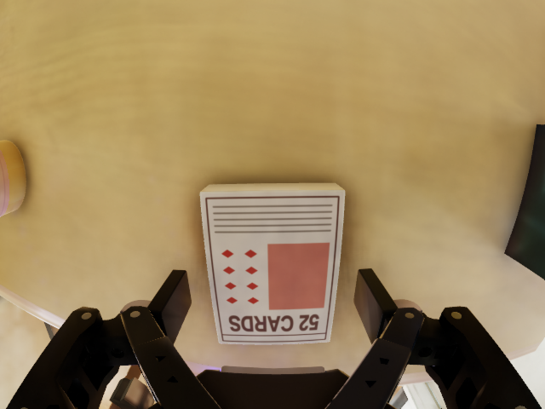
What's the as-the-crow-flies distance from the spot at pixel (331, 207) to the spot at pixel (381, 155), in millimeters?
Best guess: 43 mm.
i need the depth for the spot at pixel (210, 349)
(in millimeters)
I'd say 161 mm.
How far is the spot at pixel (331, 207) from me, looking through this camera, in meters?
Close to 0.116 m.
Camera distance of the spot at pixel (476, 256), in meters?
Around 0.145 m.
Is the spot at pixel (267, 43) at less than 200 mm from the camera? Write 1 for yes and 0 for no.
1
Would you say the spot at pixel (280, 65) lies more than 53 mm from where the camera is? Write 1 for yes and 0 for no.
1
